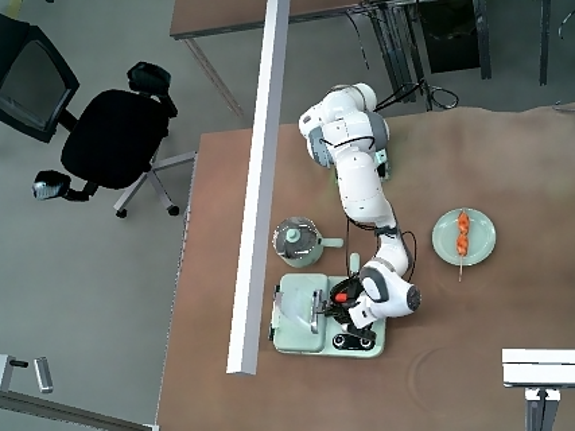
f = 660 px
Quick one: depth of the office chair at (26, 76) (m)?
~3.05m.

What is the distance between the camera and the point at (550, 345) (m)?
~1.95m.

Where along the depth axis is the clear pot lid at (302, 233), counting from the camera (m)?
~2.23m.

